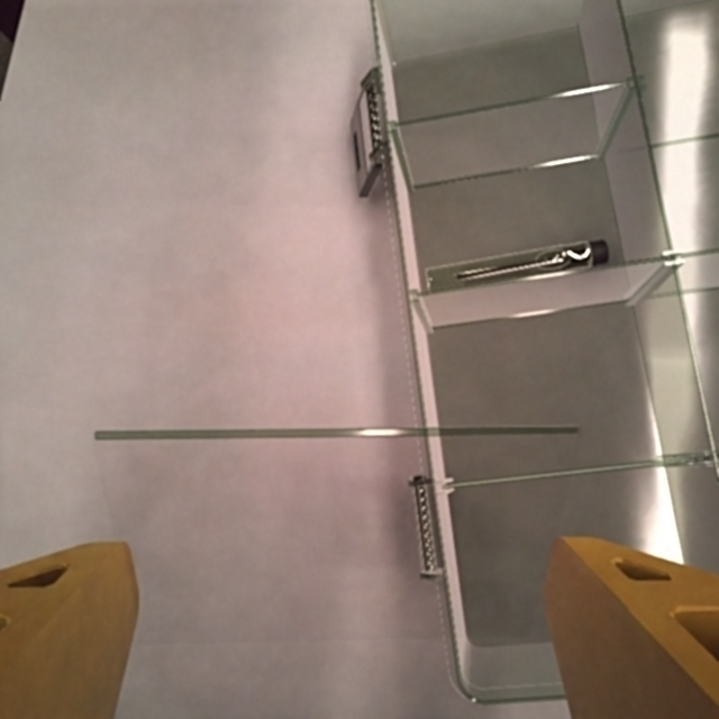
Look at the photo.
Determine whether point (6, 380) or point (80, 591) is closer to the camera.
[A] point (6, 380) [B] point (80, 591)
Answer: B
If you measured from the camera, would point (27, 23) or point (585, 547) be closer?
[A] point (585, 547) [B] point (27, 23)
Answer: A
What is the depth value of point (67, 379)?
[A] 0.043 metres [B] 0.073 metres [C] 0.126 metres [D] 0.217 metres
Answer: D
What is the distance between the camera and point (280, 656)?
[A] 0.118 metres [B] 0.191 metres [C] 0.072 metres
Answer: B
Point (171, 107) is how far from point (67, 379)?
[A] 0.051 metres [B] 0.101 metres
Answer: B
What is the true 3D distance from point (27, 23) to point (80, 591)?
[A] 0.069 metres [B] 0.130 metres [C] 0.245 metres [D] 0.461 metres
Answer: C
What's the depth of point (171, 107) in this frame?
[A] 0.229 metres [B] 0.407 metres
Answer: A
